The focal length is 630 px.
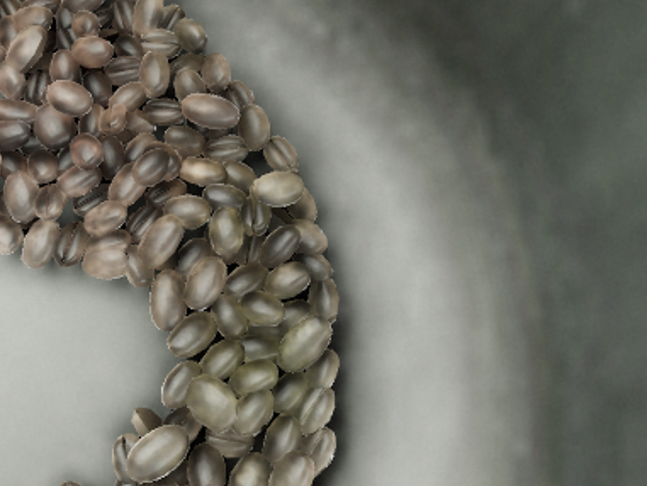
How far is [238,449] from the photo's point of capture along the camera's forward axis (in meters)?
0.128

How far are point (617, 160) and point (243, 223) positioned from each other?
2.79 inches

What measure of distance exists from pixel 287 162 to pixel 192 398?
2.23 inches

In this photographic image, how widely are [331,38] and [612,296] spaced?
0.084 metres

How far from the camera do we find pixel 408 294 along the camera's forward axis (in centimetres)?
14.5

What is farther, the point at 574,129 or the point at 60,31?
the point at 60,31

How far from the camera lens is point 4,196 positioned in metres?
0.133

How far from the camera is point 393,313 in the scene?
145 mm

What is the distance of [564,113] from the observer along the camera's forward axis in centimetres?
11.5

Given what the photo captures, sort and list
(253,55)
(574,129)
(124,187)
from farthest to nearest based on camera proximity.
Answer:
(253,55) → (124,187) → (574,129)

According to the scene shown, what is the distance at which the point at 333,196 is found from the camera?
151mm

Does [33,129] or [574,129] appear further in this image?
[33,129]

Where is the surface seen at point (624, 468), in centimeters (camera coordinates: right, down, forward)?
(4.6, 3.5, 10.6)

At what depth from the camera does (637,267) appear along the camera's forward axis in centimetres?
10.6

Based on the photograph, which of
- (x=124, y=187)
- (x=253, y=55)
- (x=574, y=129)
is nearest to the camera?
(x=574, y=129)

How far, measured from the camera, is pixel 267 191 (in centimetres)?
13.6

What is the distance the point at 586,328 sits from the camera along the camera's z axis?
4.67 inches

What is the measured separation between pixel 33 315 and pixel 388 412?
0.261 feet

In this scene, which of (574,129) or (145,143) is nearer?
(574,129)

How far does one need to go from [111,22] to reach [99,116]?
0.091 feet

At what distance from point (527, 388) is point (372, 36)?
0.272 feet

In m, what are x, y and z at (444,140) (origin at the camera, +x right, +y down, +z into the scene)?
(0.026, -0.023, 0.144)

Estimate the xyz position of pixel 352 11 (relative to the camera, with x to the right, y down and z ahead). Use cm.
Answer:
(0.7, -5.4, 14.8)
